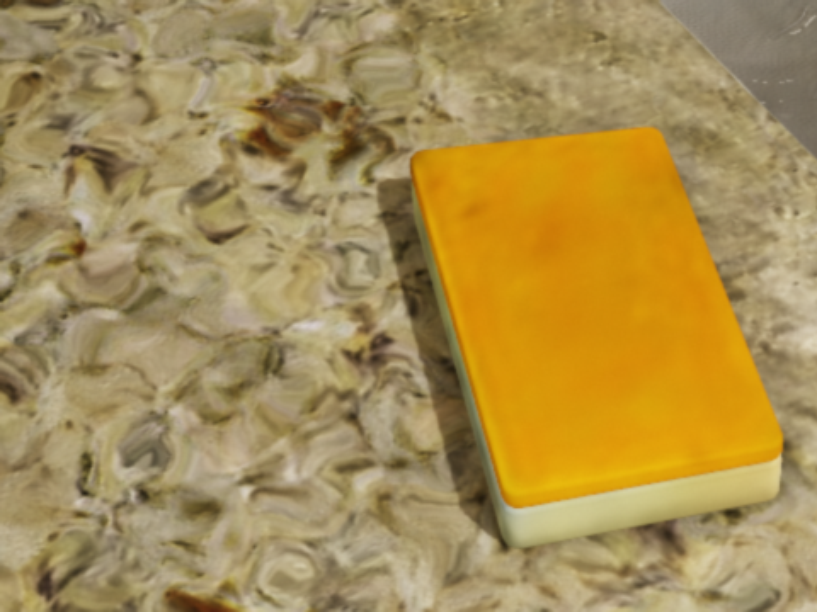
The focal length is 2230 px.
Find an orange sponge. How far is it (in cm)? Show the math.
Position in the image: (676, 410)
Endpoints: (454, 364), (724, 289)
Apparent span = sqrt((724 - 454)**2 + (364 - 289)**2) = 280 px
Real span ~ 7.1 cm
Distance = focal length * real span / apparent span = 2230 * 7.1 / 280 = 56.5 cm
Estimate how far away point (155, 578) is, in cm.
53.0
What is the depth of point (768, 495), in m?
0.545
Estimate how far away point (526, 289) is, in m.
0.561
